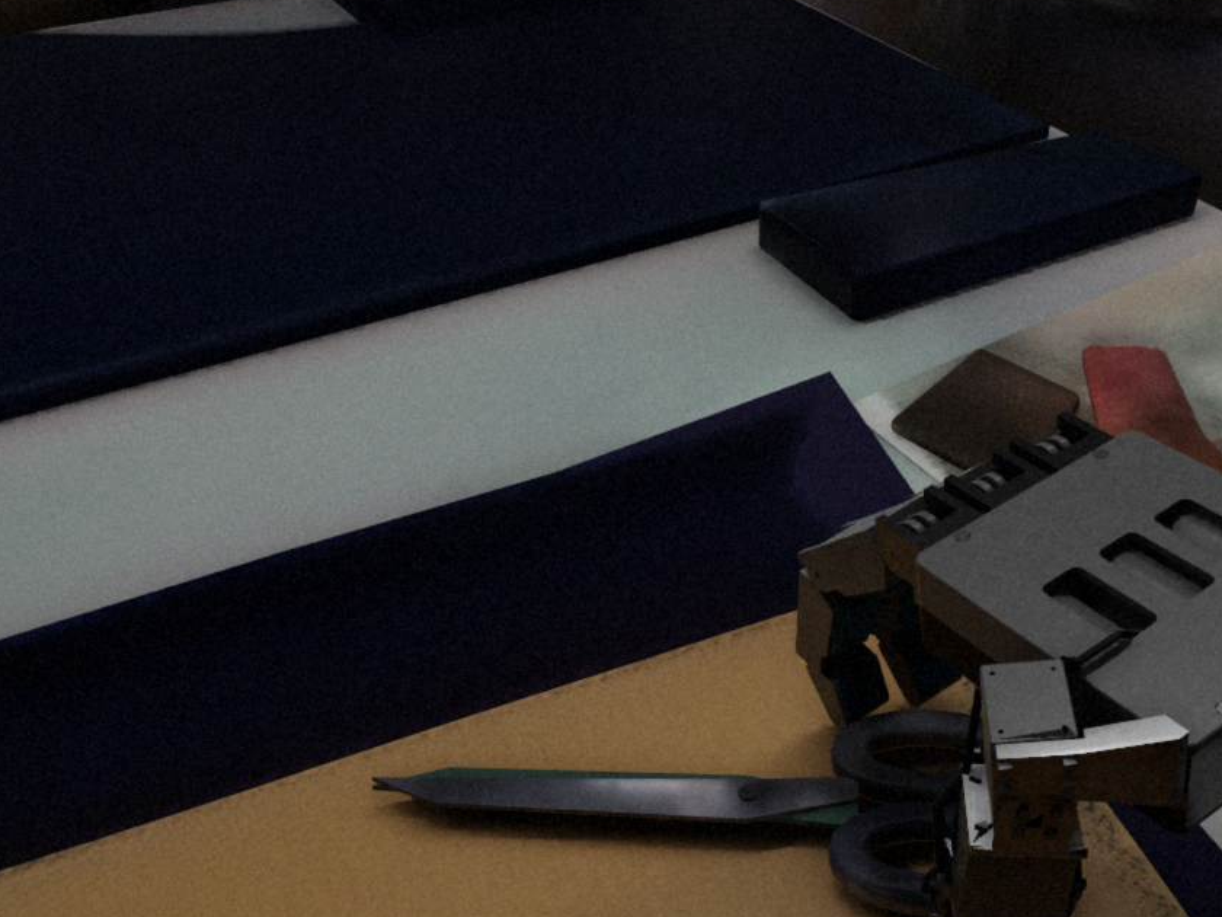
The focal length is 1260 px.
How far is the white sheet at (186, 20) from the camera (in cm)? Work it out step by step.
True size: about 28.6 cm
Endpoints: (54, 34), (338, 5)
Size in pixels = sqrt((338 - 54)^2 + (34 - 5)^2) = 285 px
Distance from the camera = focal length * true size / size in pixels = 1260 * 28.6 / 285 = 126.4 cm
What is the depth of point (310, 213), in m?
0.962
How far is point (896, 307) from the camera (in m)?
0.865
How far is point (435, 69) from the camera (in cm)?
121.1
